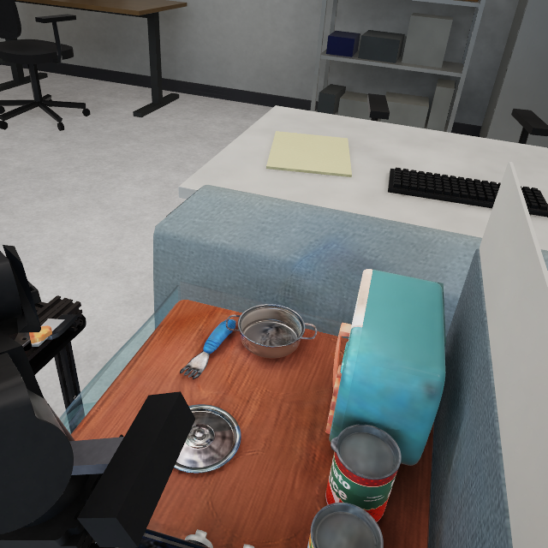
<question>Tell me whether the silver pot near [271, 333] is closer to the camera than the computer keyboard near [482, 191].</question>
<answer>yep</answer>
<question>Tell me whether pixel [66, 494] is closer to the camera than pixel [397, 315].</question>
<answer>yep</answer>
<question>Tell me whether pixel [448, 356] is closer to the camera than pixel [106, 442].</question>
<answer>nope</answer>
